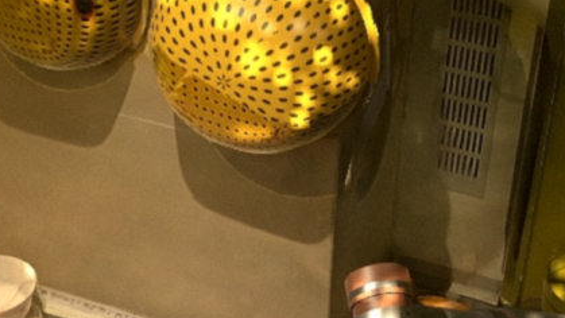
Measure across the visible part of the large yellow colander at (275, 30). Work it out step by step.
True span ≈ 21.0 cm
Edges: (153, 70), (366, 2)
Apparent span = √((366 − 153)² + (70 − 2)²) = 224 px
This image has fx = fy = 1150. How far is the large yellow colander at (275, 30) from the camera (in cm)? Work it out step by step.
Distance = focal length × true span ÷ apparent span = 1150 × 21.0 ÷ 224 = 107.8 cm
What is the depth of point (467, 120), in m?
1.397
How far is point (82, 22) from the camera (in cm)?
111.6
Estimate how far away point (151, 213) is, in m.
1.306
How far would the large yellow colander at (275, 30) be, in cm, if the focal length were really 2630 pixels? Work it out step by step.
Distance = focal length × true span ÷ apparent span = 2630 × 21.0 ÷ 224 = 246.6 cm
